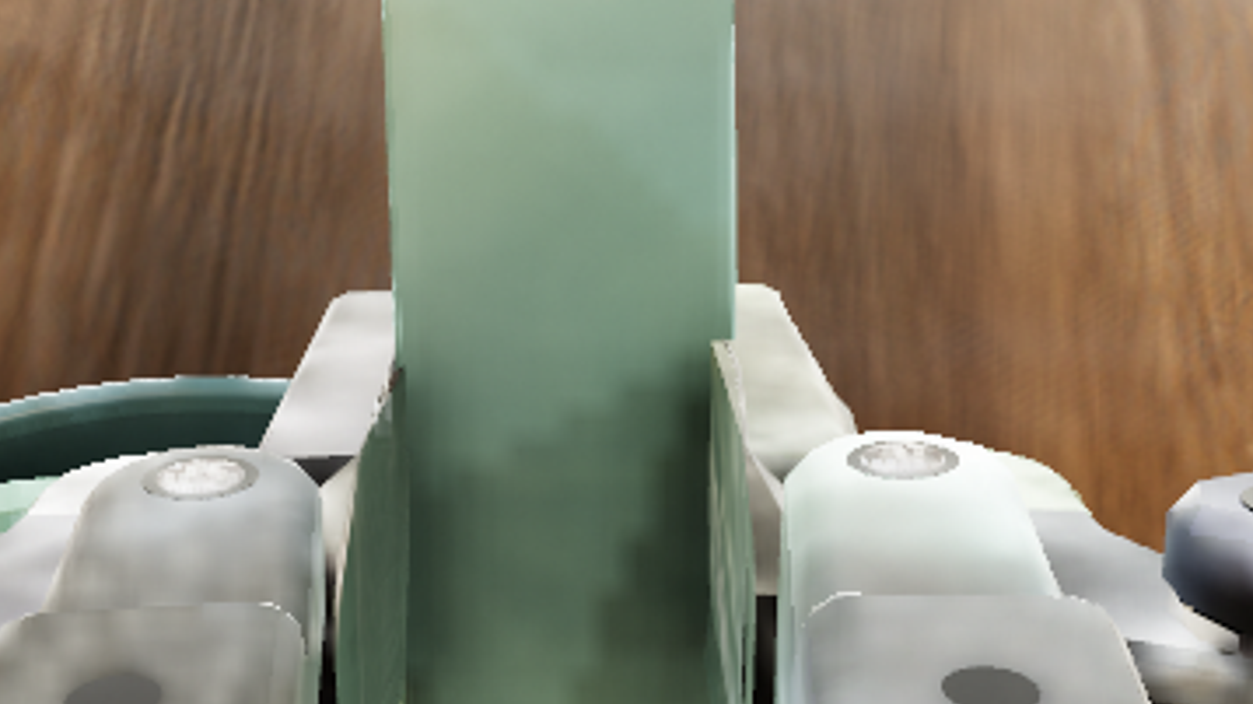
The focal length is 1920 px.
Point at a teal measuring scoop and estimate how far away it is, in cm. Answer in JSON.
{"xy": [589, 75], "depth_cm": 12.0}
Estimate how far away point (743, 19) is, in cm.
31.7
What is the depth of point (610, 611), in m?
0.125
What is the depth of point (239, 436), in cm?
22.6
